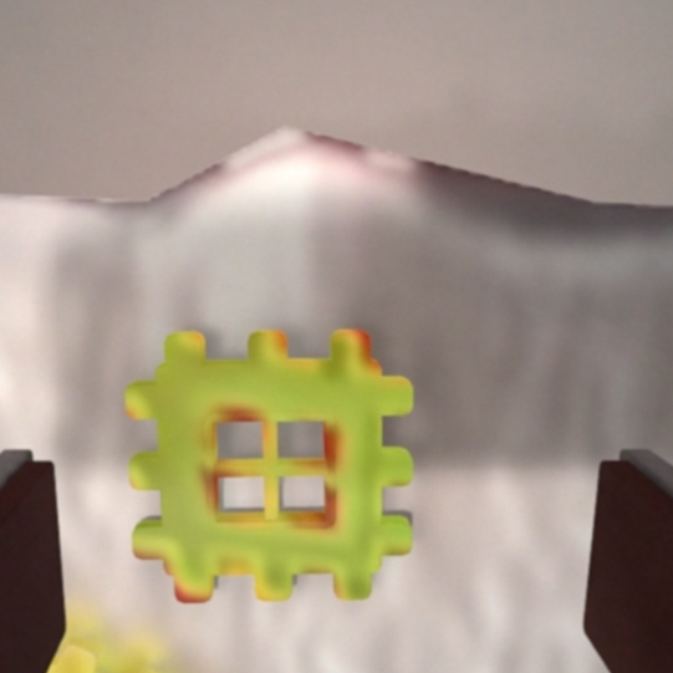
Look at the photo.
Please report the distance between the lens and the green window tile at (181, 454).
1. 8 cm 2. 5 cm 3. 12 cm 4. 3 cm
3.
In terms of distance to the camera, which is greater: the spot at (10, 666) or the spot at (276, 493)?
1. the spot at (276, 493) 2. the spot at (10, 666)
1.
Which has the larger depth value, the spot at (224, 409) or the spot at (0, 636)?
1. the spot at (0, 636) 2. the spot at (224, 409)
2.
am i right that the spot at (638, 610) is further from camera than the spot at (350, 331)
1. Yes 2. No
2.
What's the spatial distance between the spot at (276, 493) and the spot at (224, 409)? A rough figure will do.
2 cm
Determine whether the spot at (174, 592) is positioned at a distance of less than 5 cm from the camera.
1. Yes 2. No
2.
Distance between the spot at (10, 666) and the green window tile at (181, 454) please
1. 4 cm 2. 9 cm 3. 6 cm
3.
